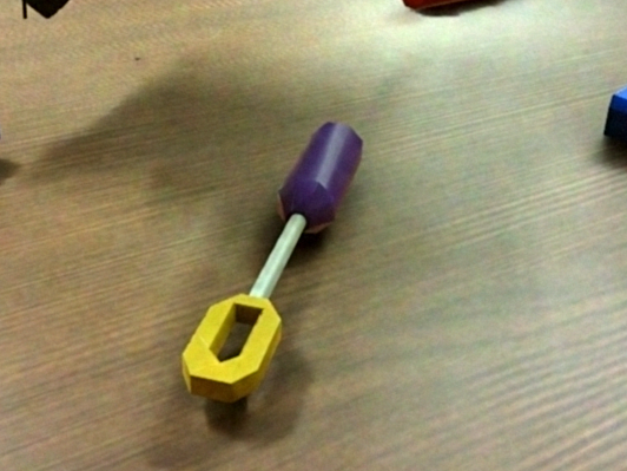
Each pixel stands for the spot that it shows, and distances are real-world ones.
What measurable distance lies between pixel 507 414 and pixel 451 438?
0.044 ft

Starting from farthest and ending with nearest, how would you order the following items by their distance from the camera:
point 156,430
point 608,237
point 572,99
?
1. point 572,99
2. point 608,237
3. point 156,430

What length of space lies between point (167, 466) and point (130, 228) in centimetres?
8.2

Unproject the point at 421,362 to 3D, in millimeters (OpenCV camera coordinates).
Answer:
(22, 26, 177)

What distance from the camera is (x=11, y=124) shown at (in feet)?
0.870

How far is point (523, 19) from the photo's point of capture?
38.3cm

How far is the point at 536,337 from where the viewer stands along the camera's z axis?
186mm

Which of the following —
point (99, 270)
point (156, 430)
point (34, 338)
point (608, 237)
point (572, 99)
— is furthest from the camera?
point (572, 99)

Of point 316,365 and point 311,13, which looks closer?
point 316,365

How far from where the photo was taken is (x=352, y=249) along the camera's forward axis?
212 millimetres

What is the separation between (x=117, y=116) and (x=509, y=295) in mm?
144

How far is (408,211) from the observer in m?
0.230

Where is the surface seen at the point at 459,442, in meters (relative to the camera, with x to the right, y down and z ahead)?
(0.027, 0.038, 0.158)

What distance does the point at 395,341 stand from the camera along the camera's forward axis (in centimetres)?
18.2

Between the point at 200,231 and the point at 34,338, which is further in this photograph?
the point at 200,231

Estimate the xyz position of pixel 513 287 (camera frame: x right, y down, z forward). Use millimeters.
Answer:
(47, 12, 202)

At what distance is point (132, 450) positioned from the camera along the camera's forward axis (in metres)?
0.152

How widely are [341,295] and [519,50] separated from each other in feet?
0.631

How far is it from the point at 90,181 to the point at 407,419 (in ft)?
0.395

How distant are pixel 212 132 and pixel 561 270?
117 mm

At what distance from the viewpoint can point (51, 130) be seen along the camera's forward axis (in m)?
0.263

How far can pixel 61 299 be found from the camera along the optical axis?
7.43 inches
